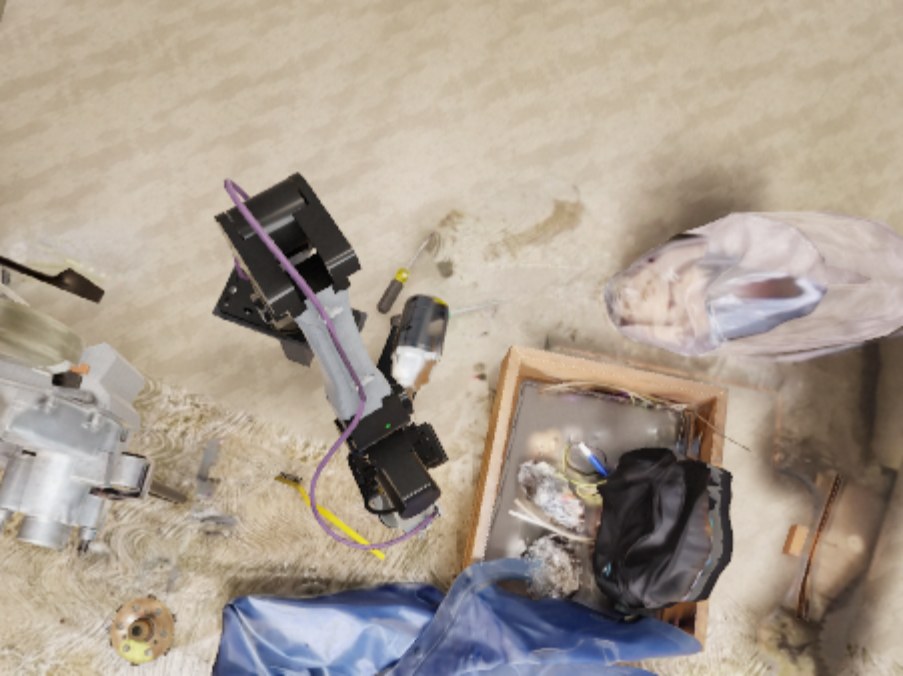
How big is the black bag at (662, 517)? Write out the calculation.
Real size ≈ 24.0 cm
Edges: (662, 448), (662, 607)
Size in the image = 607 − 448 = 159 px
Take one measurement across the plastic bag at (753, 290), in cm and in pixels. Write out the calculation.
Real size ≈ 22.3 cm
Edges: (751, 212), (755, 353)
Size in the image = √((755 − 751)² + (353 − 212)²) = 141 px
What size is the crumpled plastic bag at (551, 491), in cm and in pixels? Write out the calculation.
Real size ≈ 12.4 cm
Edges: (520, 466), (584, 519)
Size in the image = √((584 − 520)² + (519 − 466)²) = 83 px
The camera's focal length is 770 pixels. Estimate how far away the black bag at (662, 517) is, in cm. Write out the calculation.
Depth = focal length × real size ÷ size in the image = 770 × 24.0 ÷ 159 = 116.2 cm
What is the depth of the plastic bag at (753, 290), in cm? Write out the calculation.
Depth = focal length × real size ÷ size in the image = 770 × 22.3 ÷ 141 = 121.8 cm
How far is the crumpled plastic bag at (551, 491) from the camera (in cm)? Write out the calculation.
Depth = focal length × real size ÷ size in the image = 770 × 12.4 ÷ 83 = 115.0 cm
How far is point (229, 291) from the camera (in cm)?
111.2
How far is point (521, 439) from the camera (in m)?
1.241
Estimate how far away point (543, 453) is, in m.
1.236
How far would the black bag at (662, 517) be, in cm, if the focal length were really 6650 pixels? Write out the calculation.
Depth = focal length × real size ÷ size in the image = 6650 × 24.0 ÷ 159 = 1003.8 cm
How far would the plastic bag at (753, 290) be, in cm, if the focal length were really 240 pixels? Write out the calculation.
Depth = focal length × real size ÷ size in the image = 240 × 22.3 ÷ 141 = 38.0 cm
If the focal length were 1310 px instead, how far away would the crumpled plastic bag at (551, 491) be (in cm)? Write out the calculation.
Depth = focal length × real size ÷ size in the image = 1310 × 12.4 ÷ 83 = 195.7 cm
